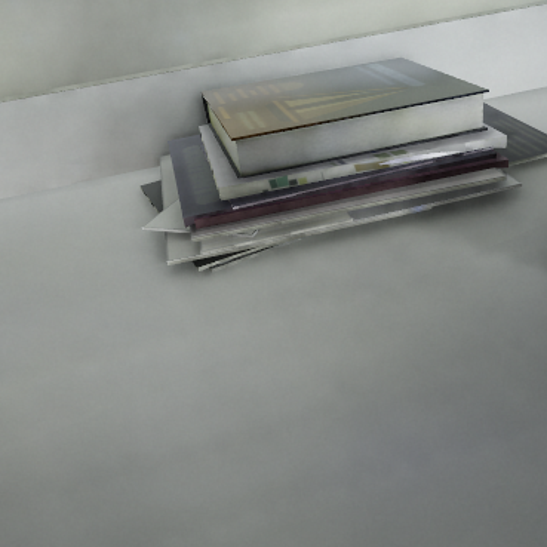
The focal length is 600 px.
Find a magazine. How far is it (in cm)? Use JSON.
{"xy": [294, 214], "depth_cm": 49.1}
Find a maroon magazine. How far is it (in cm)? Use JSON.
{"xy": [220, 217], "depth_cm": 48.6}
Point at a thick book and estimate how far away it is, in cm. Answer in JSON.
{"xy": [402, 89], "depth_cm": 56.8}
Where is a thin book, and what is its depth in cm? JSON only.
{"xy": [237, 186], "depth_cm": 49.7}
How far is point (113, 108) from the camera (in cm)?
65.2
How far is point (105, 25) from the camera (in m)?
0.629
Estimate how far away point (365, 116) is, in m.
0.517
